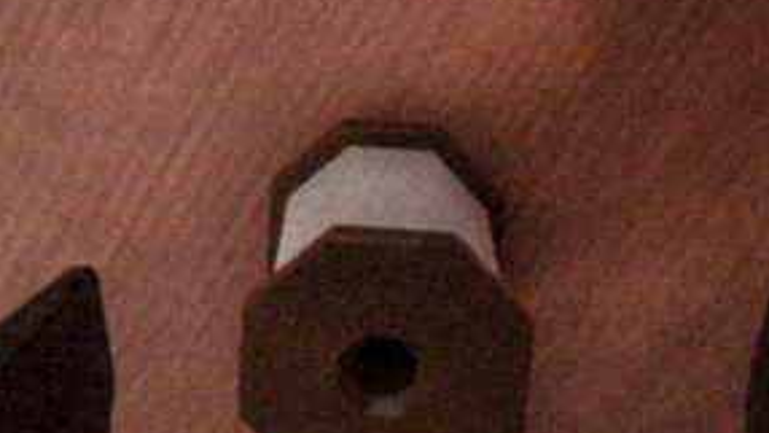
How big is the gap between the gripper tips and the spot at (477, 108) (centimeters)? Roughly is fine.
The Euclidean distance from the gripper fingertips to the spot at (477, 108) is 5 cm.

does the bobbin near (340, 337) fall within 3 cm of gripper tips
Yes

